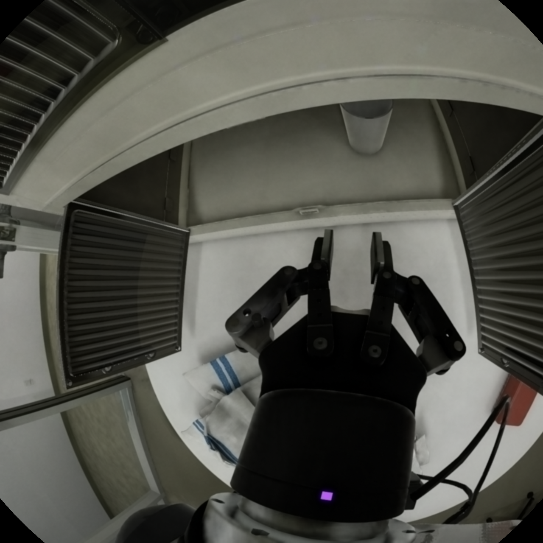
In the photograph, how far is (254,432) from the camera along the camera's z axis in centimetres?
7.8

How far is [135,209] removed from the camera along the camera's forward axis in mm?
295

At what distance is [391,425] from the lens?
0.06 meters

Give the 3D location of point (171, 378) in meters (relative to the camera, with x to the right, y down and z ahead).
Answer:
(-0.198, 0.211, 0.424)

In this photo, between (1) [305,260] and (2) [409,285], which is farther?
(1) [305,260]

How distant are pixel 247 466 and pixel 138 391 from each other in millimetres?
1858

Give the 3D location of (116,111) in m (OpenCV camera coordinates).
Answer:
(-0.070, -0.072, 0.078)

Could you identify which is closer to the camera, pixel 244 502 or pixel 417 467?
pixel 244 502

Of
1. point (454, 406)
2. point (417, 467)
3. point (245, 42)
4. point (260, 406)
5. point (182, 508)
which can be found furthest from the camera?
point (454, 406)

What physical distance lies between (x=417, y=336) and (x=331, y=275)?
211 mm

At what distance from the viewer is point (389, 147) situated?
0.30 meters

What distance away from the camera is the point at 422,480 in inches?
10.14

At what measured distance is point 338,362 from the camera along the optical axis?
0.10 meters

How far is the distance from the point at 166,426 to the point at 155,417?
0.381 feet

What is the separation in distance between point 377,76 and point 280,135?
32.6cm

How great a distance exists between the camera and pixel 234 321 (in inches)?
5.11

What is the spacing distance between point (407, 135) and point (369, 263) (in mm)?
211

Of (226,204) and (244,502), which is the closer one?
(244,502)

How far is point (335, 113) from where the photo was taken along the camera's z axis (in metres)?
0.33

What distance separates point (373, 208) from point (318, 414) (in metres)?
0.26

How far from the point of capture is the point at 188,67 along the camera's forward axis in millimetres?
63

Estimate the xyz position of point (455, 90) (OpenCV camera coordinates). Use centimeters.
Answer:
(8.1, -8.0, 6.4)

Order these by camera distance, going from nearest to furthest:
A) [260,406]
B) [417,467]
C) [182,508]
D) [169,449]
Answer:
[260,406] < [182,508] < [417,467] < [169,449]
